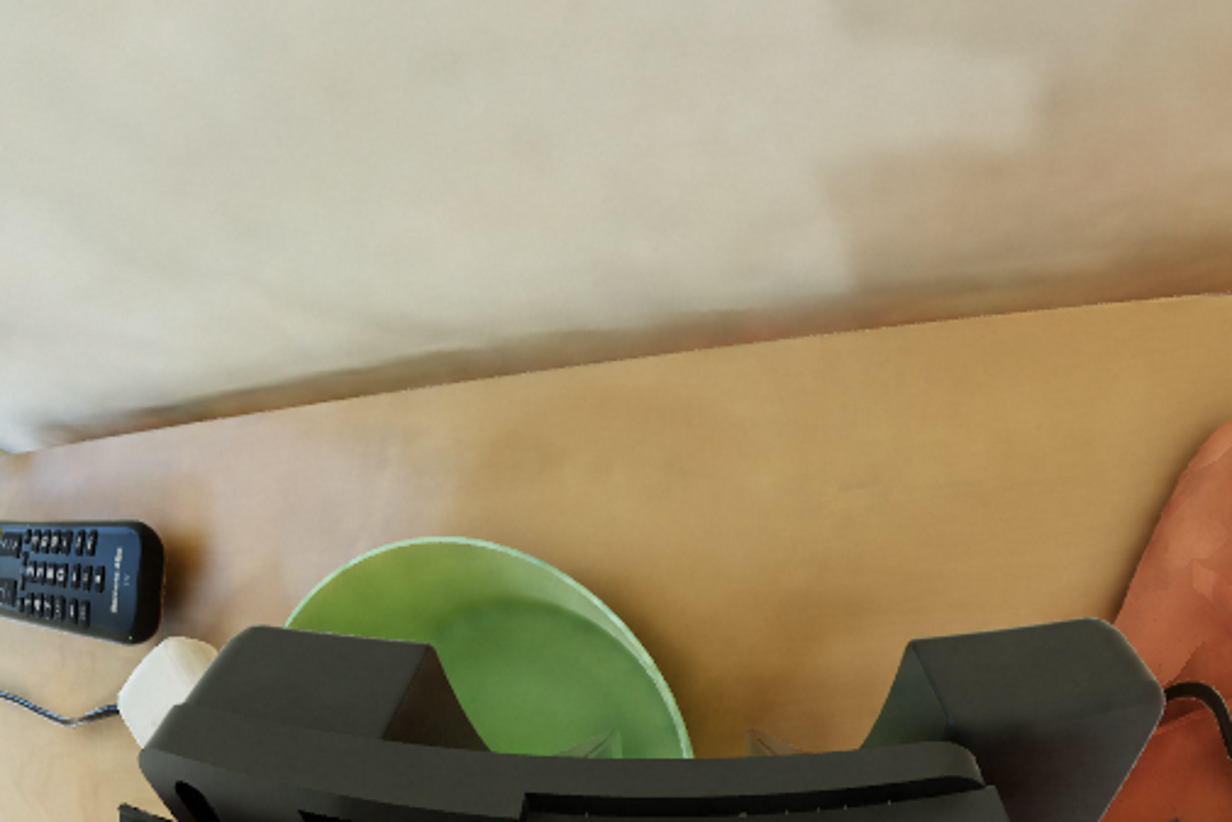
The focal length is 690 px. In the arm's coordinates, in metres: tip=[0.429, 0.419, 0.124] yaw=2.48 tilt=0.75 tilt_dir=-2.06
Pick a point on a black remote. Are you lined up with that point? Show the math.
Black remote: pixel (67, 574)
Going straight down, the gripper lands at: (700, 727)
Error right in the picture ≈ -0.262 m
Error up in the picture ≈ 0.027 m
Picture right, in the arm's axes = (cos(yaw), sin(yaw)) = (cos(2.48), sin(2.48)) = (-0.789, 0.614)
Picture up, in the arm's axes = (-sin(yaw), cos(yaw)) = (-0.614, -0.789)
Move = error right × picture right + error up × picture up = -0.262 × (-0.789, 0.614) + 0.027 × (-0.614, -0.789) = (0.190, -0.182) m
New position = tip + move = (0.429, 0.419) + (0.190, -0.182) = (0.619, 0.237) m
Distance to move = √(0.190² + (-0.182)²) = 0.263 m
Lined up (within 0.02 m)? 0.263 ≥ 0.02, so no
